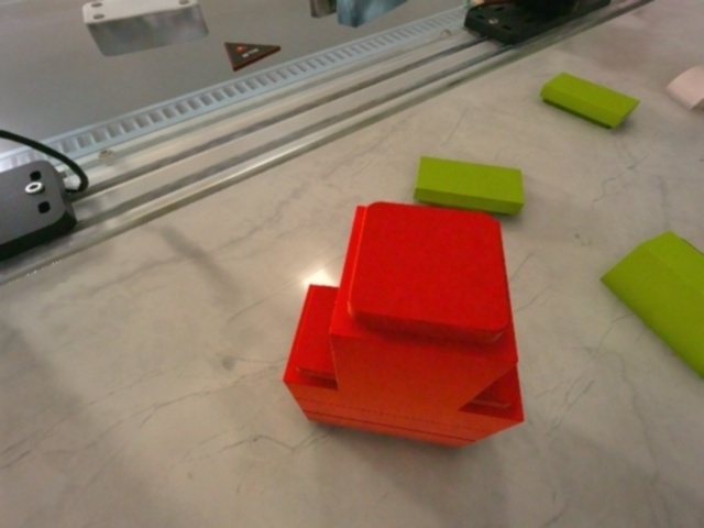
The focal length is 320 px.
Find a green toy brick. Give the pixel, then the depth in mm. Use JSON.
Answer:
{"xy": [477, 184], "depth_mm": 198}

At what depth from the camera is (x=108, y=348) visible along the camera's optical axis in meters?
0.155

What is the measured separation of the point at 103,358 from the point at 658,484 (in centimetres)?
23.8

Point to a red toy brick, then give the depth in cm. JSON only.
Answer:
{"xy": [408, 304], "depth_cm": 5.3}

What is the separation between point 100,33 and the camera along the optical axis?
0.312 metres

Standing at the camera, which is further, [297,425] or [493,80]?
[493,80]

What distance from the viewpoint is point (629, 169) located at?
0.226 meters

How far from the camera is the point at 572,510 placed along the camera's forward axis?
118mm

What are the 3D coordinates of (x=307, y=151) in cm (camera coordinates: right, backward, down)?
(-3.5, -25.1, -8.8)

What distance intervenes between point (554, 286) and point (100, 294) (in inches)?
9.54

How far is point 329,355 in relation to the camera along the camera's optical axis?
0.286 feet

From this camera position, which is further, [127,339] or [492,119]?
[492,119]

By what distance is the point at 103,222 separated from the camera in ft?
0.664

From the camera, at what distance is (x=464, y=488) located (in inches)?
4.80

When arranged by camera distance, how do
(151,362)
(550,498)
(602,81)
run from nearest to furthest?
(550,498) → (151,362) → (602,81)

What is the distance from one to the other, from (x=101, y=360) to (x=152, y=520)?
0.074 meters

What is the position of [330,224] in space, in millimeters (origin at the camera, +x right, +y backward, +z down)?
(-13, -199, -24)

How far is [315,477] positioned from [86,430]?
9.8 cm

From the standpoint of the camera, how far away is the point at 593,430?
0.436 ft
